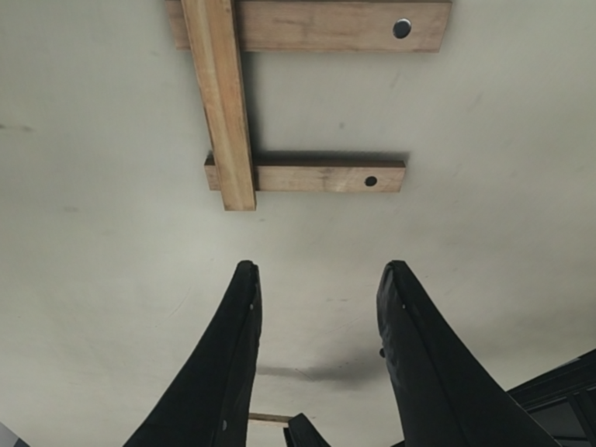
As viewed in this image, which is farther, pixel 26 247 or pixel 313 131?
pixel 26 247

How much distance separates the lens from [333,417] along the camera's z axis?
507 millimetres

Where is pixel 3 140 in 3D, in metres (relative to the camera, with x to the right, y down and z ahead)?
(-0.158, -0.045, 0.173)

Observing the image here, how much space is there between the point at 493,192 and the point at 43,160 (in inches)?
10.30

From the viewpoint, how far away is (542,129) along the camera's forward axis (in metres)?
0.165

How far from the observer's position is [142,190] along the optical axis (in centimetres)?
19.6

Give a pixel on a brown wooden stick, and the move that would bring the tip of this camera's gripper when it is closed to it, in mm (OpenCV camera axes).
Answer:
(215, 89), offset (-43, -74, 33)

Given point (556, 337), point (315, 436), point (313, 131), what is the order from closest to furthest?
1. point (313, 131)
2. point (556, 337)
3. point (315, 436)

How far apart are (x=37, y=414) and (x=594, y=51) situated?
0.763 m

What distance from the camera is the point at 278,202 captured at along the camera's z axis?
20.1 centimetres

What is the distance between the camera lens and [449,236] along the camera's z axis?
221 millimetres

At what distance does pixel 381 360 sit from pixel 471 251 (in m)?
0.187

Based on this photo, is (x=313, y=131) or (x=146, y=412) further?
(x=146, y=412)

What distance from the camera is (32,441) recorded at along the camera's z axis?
637mm

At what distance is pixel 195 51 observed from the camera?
12.8 cm

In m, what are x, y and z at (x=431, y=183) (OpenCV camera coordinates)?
(0.078, -0.024, 0.190)

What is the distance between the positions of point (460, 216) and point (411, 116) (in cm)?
8.3

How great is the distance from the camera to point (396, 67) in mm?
145
